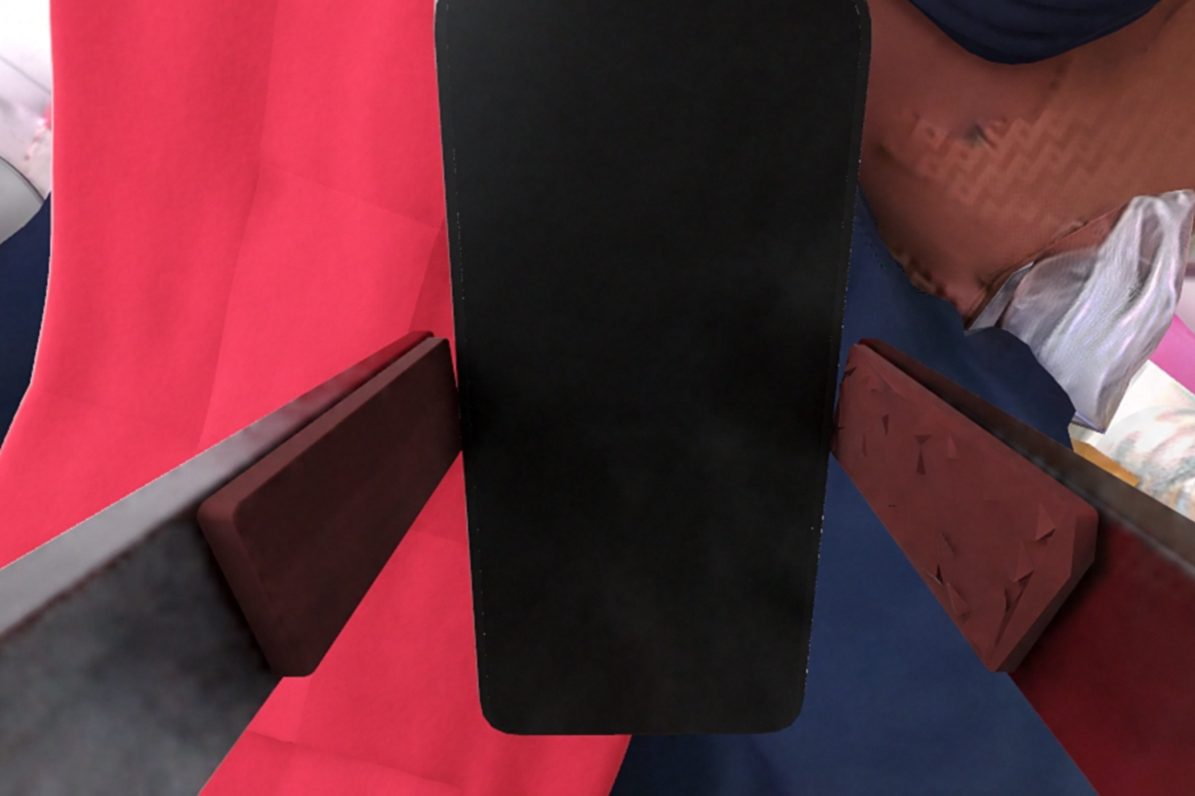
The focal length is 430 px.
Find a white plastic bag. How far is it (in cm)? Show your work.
Position in the image: (1111, 295)
Opposite edges: (1045, 370), (1187, 189)
Size in pixels = sqrt((1187 - 1045)^2 + (370 - 189)^2) = 230 px
Actual size: about 13.4 cm
Depth = focal length * actual size / size in pixels = 430 * 13.4 / 230 = 25.1 cm
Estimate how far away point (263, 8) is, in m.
0.14
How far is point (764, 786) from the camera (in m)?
0.25
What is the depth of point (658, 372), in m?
0.07
